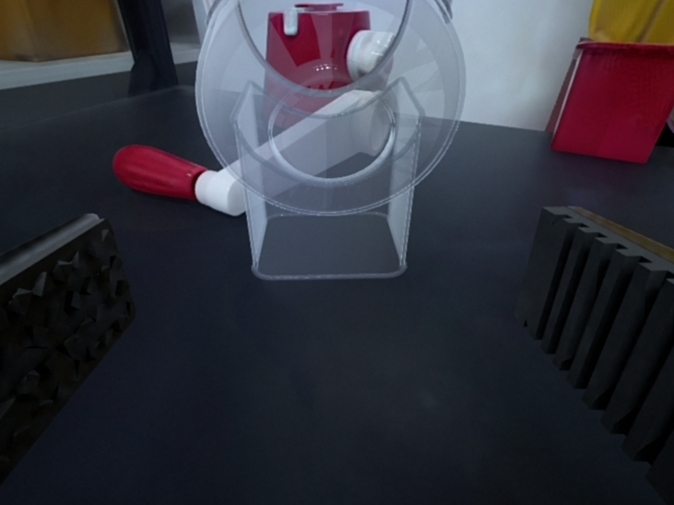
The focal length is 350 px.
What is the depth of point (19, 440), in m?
0.046
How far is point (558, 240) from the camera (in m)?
0.060
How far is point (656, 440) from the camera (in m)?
0.044
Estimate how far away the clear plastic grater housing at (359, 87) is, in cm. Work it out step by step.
Physical size ≈ 6.2 cm
Edge pixels: (195, 87), (466, 87)
Size in the image = 466 − 195 = 271 px
Depth = focal length × physical size / size in the image = 350 × 6.2 / 271 = 8.0 cm
